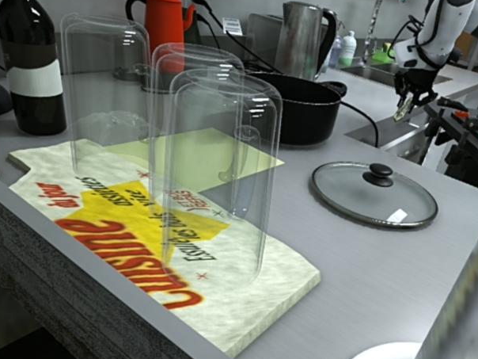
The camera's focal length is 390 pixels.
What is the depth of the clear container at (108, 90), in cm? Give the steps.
Actual span ≈ 23.0 cm
Opposite edges: (104, 15), (113, 184)
Span in the image = √((113 - 104)² + (184 - 15)²) = 169 px
Distance from the camera = focal length × actual span / span in the image = 390 × 23.0 / 169 = 53.1 cm
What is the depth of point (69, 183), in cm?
56.1
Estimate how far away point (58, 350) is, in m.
1.244
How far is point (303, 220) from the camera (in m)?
0.610
